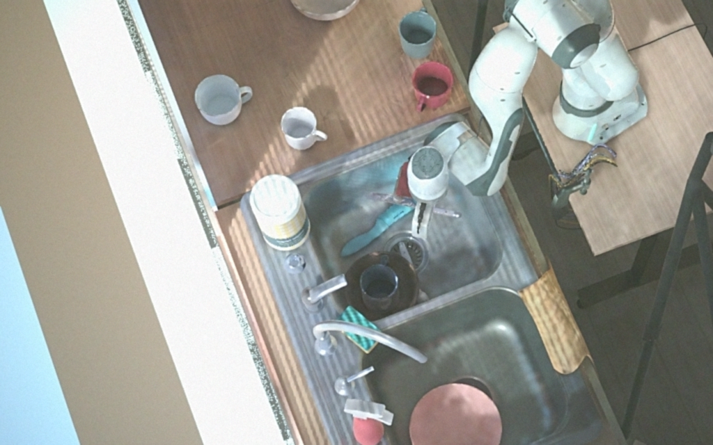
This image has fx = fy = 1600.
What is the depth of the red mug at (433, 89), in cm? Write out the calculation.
Real span ~ 10.8 cm
Edge pixels: (429, 62), (437, 107)
Span in pixels = sqrt((437 - 429)**2 + (107 - 62)**2) = 46 px
Distance from the camera = focal length * real span / span in pixels = 1600 * 10.8 / 46 = 375.7 cm
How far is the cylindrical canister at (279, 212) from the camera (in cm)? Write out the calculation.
Real span ~ 10.6 cm
Edge pixels: (257, 221), (302, 203)
Span in pixels = sqrt((302 - 257)**2 + (221 - 203)**2) = 48 px
Distance from the camera = focal length * real span / span in pixels = 1600 * 10.6 / 48 = 353.3 cm
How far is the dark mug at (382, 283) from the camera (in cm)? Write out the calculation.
Real span ~ 8.4 cm
Edge pixels: (361, 288), (397, 281)
Span in pixels = sqrt((397 - 361)**2 + (288 - 281)**2) = 37 px
Distance from the camera = focal length * real span / span in pixels = 1600 * 8.4 / 37 = 363.2 cm
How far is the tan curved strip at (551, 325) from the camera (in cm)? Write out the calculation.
Real span ~ 8.3 cm
Edge pixels: (539, 331), (572, 316)
Span in pixels = sqrt((572 - 539)**2 + (331 - 316)**2) = 36 px
Distance from the camera = focal length * real span / span in pixels = 1600 * 8.3 / 36 = 368.9 cm
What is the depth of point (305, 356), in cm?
353.1
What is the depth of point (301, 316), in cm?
356.6
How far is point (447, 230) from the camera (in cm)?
380.4
